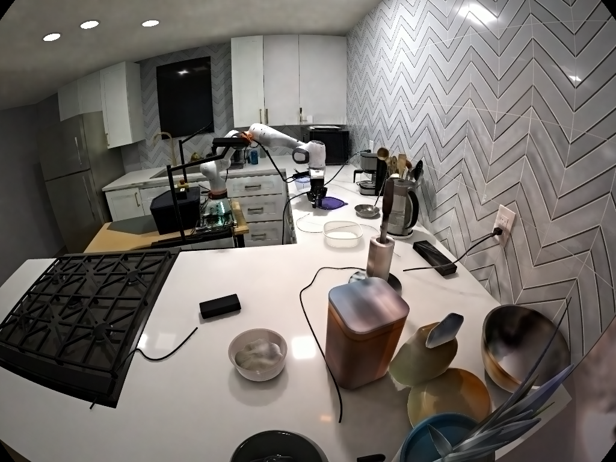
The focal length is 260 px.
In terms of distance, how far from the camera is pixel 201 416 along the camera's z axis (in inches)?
16.34

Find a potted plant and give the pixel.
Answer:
(452, 428)

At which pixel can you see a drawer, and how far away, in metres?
[252,187], 2.307 metres

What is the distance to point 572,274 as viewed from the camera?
0.397 m

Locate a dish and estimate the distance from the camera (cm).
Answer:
[233, 347], 54.6 cm

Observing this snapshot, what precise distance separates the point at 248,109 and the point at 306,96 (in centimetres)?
56.9

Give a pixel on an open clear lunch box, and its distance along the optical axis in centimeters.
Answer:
(346, 232), 114.9 centimeters

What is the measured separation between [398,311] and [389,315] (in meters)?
0.021

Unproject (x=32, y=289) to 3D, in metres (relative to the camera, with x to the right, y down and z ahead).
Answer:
(-1.262, 0.269, 0.666)

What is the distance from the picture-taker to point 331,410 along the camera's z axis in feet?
1.465

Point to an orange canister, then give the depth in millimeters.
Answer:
(353, 361), 431 millimeters

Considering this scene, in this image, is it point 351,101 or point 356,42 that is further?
point 351,101

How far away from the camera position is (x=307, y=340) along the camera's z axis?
24.58 inches

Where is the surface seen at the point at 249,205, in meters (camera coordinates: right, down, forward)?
(-0.555, -0.242, 2.382)

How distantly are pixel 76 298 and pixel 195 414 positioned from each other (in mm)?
683

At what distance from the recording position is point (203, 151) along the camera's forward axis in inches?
104.79

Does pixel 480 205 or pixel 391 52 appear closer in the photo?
pixel 480 205

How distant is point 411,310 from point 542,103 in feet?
2.384

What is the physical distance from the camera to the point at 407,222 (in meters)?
1.043

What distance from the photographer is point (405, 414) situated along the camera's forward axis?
421mm

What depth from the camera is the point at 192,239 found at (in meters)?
1.473

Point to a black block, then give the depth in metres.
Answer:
(232,305), 0.702 metres

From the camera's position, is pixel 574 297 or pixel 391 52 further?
pixel 391 52
